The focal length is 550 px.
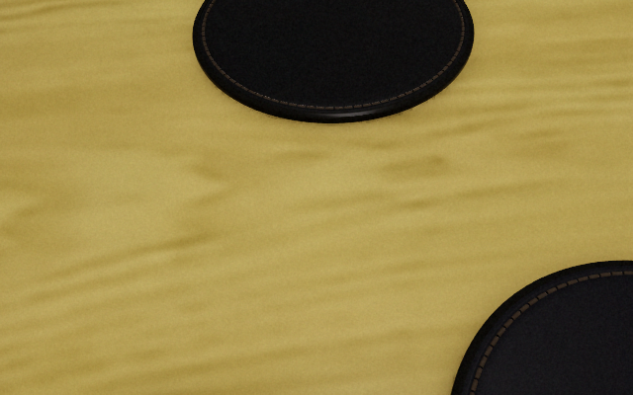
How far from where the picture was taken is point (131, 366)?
0.141 m

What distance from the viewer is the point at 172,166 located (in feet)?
0.600

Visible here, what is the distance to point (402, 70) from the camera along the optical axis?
0.668 ft

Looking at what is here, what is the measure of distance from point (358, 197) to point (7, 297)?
0.347 ft

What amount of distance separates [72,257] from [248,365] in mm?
64

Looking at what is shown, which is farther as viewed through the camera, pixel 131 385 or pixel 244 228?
pixel 244 228

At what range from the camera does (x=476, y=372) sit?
13.4 cm

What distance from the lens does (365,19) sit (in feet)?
0.732

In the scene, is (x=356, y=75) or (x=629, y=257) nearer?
(x=629, y=257)

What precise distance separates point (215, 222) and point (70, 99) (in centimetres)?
8.4

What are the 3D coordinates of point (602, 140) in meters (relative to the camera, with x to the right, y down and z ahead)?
(0.097, -0.019, 0.185)

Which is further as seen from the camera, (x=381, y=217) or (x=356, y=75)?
(x=356, y=75)

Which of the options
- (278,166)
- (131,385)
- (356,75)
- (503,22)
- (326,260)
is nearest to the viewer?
(131,385)

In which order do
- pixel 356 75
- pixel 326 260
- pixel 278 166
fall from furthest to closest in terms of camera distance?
pixel 356 75
pixel 278 166
pixel 326 260

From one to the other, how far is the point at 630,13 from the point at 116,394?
0.239m

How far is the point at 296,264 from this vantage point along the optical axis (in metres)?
0.159

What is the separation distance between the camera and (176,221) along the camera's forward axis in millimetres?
169

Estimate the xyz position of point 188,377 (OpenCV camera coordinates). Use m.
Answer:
(-0.032, 0.046, 0.139)

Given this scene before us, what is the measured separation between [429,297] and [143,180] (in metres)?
0.098

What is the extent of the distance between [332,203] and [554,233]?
6.7 cm

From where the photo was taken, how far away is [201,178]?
179 mm

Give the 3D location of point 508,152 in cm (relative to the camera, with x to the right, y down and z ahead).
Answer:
(6.4, -1.5, 18.3)

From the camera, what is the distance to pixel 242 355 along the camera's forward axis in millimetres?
142
